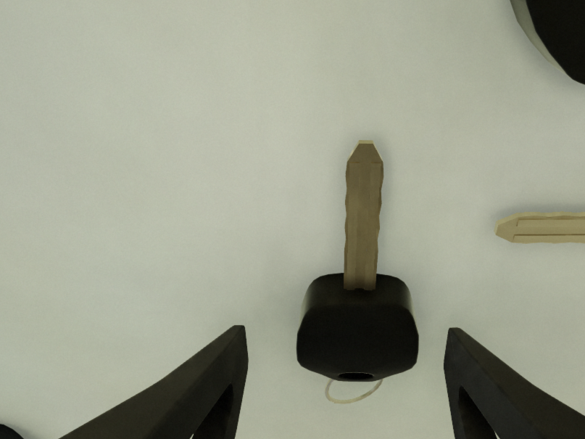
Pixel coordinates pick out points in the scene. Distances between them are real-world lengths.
Please determine how far apart the point at (516, 238) and the point at (367, 232) are. approx. 0.034 m
I'm wondering how far the point at (497, 398) is from the point at (201, 373). approx. 0.057 m
What's the z-distance of the point at (201, 373) from the camera? approx. 0.084 m
What's the range from the camera to the point at (516, 238)? approx. 0.087 m
